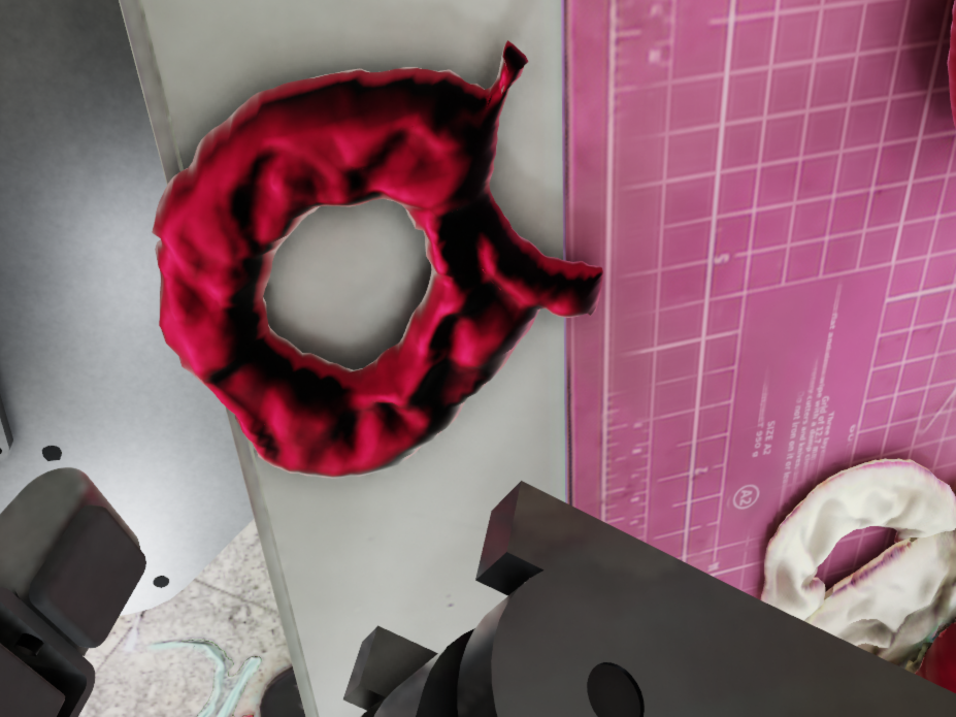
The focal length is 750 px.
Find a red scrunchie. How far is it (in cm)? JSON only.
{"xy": [421, 135], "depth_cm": 16.5}
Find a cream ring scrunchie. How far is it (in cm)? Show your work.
Pixel: (903, 498)
Endpoints: (765, 579), (936, 476)
Apparent size = √((936 - 765)² + (579 - 476)²) = 200 px
Real size ≈ 6.9 cm
Distance = focal length · real size / apparent size = 750 · 6.9 / 200 = 25.9 cm
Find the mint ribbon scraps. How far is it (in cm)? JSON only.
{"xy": [230, 691], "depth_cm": 125.6}
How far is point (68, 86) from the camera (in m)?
0.436
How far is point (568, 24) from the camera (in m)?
0.177
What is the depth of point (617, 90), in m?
0.187
